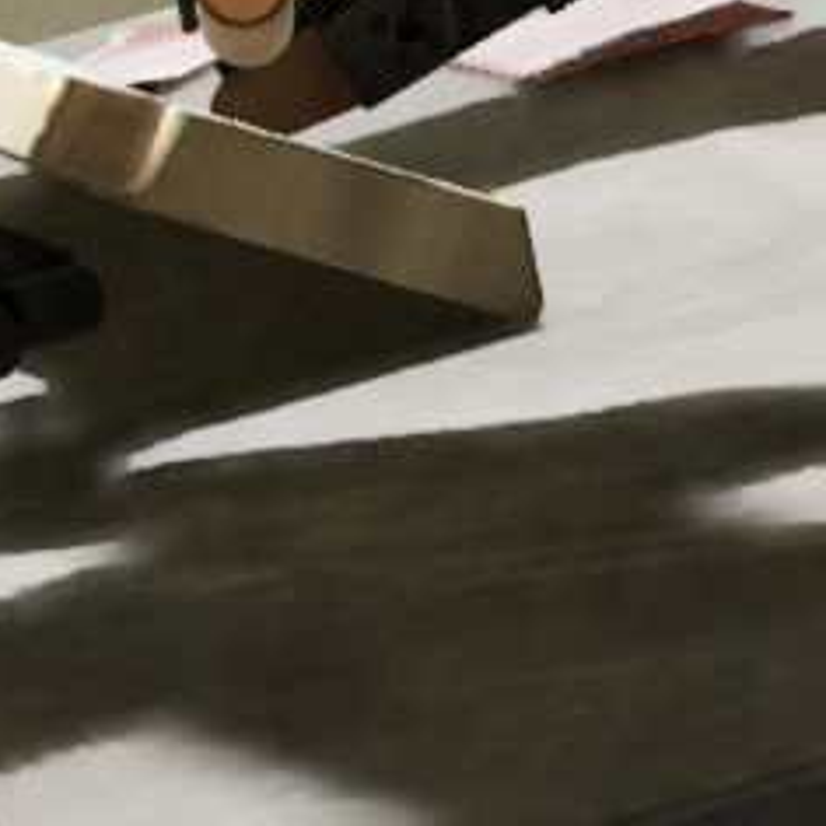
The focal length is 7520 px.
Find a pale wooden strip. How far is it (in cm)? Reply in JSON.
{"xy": [411, 222], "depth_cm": 125.3}
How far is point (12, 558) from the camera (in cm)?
115.6
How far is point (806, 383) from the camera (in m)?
1.136
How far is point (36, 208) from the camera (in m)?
1.600
